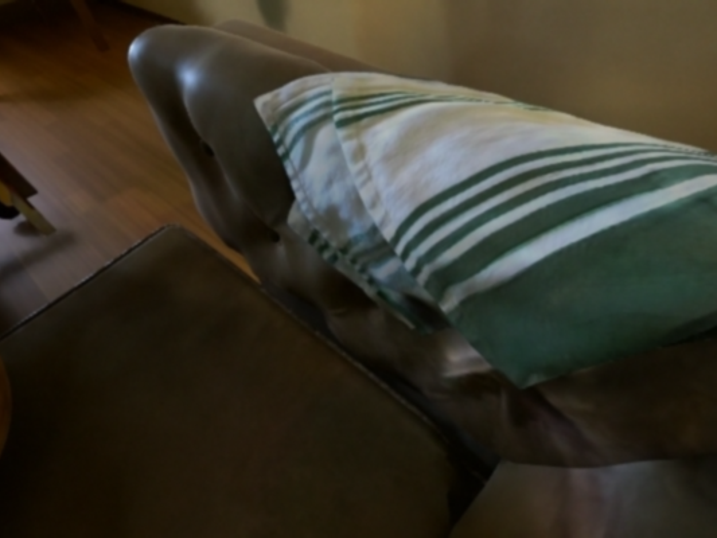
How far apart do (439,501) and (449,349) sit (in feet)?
0.48

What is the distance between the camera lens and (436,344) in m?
0.34

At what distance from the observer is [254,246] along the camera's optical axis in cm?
50.6

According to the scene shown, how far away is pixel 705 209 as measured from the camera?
15.7 cm

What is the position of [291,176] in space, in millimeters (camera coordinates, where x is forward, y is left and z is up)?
(302, 52, 72)

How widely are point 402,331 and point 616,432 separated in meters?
0.18

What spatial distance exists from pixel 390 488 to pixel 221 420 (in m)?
0.19

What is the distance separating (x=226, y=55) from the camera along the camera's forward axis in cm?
36.2

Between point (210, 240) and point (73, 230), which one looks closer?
point (210, 240)

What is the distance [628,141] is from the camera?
21.4cm

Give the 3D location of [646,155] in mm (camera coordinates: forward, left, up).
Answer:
(192, -150, 59)

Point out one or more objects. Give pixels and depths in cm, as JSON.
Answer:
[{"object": "green striped dish towel", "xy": [561, 249], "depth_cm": 16.8}]

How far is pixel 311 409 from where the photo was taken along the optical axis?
40.7 centimetres

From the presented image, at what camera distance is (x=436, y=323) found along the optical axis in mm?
281

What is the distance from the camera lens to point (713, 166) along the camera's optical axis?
0.599 feet

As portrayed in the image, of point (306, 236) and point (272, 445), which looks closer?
point (306, 236)

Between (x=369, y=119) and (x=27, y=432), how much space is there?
47.9cm

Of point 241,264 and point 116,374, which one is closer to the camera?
point 116,374
